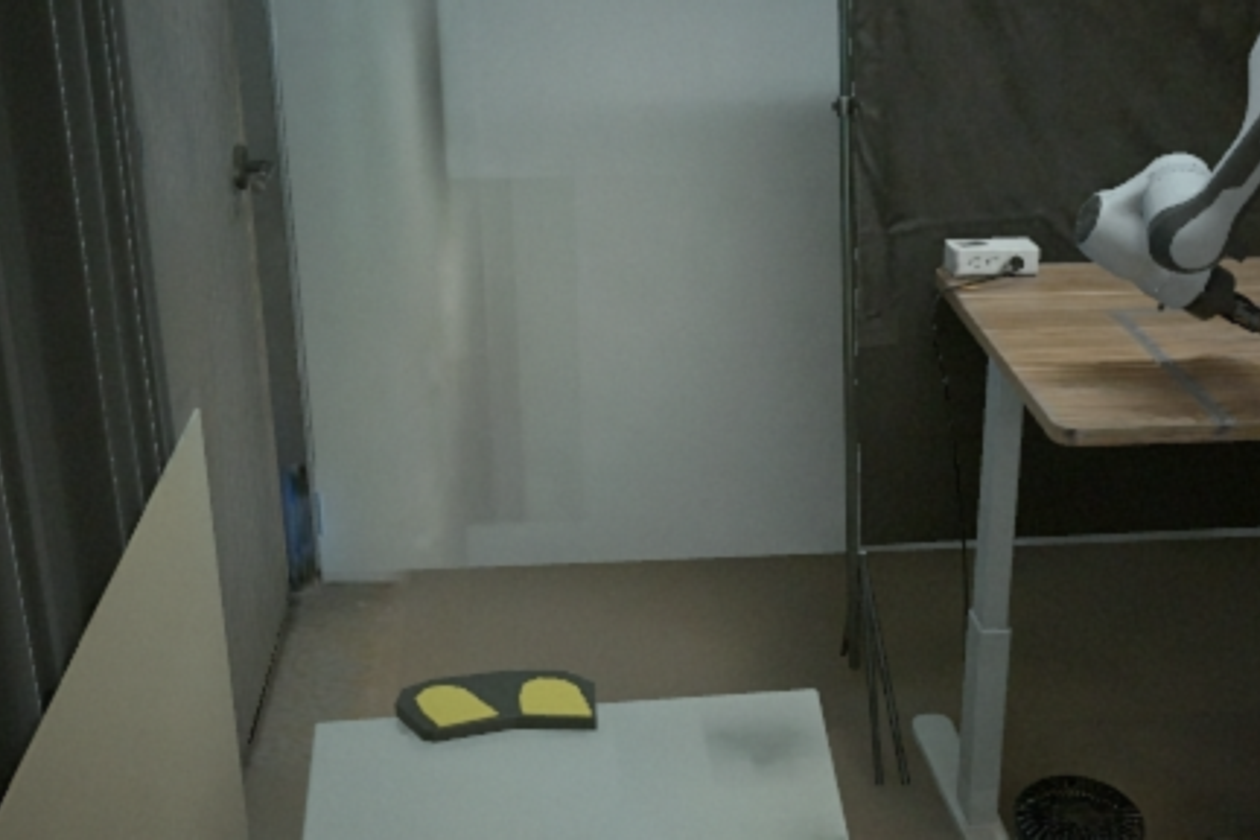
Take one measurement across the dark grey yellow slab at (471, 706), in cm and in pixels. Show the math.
Real span ≈ 29.4 cm
Endpoints: (397, 712), (594, 697)
Span in the image = √((594 − 397)² + (712 − 697)²) = 198 px
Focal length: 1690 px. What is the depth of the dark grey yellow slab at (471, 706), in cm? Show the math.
Distance from the camera = focal length × real span ÷ span in the image = 1690 × 29.4 ÷ 198 = 250.9 cm
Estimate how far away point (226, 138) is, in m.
3.062
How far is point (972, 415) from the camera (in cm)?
289.8
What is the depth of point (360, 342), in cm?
352.8
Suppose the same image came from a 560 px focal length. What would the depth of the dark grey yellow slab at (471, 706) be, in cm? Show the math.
Distance from the camera = focal length × real span ÷ span in the image = 560 × 29.4 ÷ 198 = 83.2 cm
